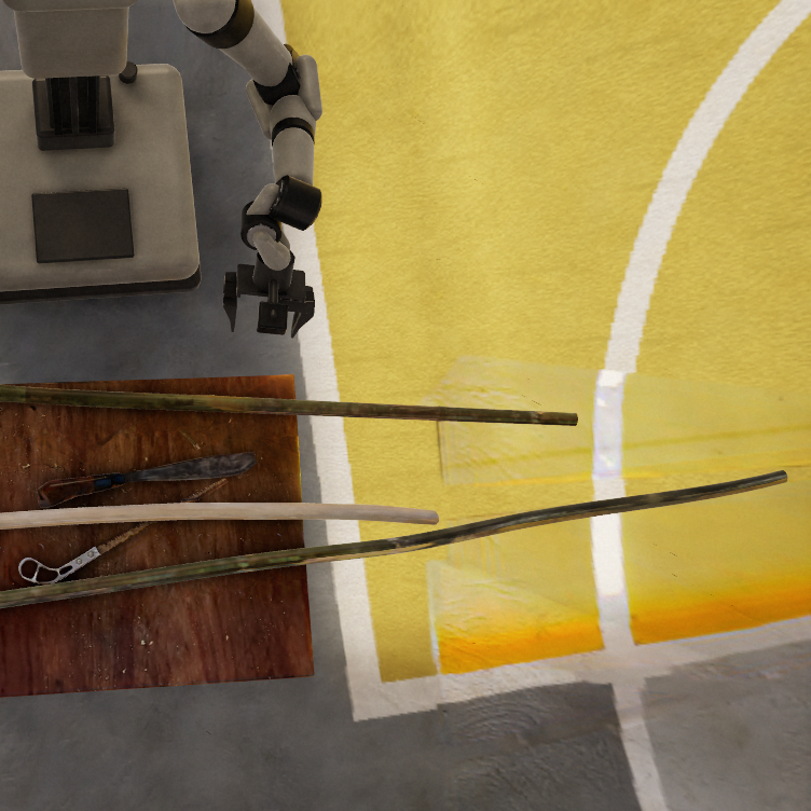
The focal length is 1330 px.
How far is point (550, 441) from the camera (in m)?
2.980
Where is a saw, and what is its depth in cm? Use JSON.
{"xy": [110, 545], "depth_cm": 213.2}
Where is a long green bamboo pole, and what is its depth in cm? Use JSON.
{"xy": [688, 495], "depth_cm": 228.0}
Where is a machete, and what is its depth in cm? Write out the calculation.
Pixel: (72, 488)
Opposite edges: (37, 495), (255, 458)
Apparent size = √((255 − 37)² + (495 − 458)²) = 221 px
Physical size ≈ 35.9 cm
Distance from the camera = focal length × physical size / apparent size = 1330 × 35.9 / 221 = 216.0 cm
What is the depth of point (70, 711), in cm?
275.2
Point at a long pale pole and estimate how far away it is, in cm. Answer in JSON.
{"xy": [79, 517], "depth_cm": 210.7}
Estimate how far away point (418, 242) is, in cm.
302.7
